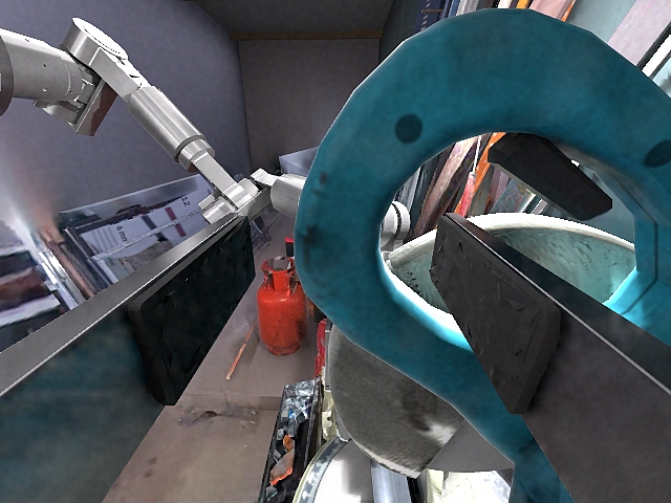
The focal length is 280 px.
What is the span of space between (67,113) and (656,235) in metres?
0.827

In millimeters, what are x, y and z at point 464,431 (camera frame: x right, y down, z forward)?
(118, 164, 253)

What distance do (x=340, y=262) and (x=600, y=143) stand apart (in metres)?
0.093

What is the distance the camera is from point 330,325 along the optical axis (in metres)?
0.381

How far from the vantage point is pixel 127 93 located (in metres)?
0.513

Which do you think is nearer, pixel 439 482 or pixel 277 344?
pixel 439 482

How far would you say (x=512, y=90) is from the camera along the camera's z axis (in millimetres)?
82

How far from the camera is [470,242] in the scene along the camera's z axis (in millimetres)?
66

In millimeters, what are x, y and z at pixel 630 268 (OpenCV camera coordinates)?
(183, 11, 172)

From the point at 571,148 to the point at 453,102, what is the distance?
0.160ft

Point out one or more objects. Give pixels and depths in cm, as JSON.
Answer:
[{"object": "gas cylinder", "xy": [291, 322], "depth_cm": 157.7}]

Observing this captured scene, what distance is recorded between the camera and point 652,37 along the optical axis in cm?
40.9

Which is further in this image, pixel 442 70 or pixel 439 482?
pixel 439 482

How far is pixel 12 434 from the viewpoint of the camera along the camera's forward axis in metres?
0.028

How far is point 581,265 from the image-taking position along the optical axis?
0.561ft

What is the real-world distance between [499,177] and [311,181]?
86.5 centimetres

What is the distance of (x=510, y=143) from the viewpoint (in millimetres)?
97

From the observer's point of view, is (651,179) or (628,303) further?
(628,303)
